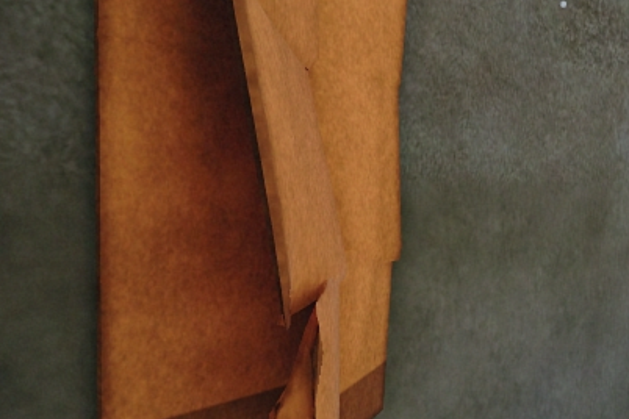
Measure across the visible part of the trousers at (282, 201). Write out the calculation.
Real span: about 12.6 cm
Endpoints: (95, 201), (400, 201)
Span in pixels = 400 - 95 = 305 px
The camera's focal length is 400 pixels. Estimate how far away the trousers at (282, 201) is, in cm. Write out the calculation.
Depth = focal length * real span / span in pixels = 400 * 12.6 / 305 = 16.5 cm
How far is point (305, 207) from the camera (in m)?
0.114
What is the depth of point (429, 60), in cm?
21.4
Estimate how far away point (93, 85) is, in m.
0.133
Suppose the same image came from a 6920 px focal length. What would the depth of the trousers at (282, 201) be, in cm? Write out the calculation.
Depth = focal length * real span / span in pixels = 6920 * 12.6 / 305 = 285.9 cm
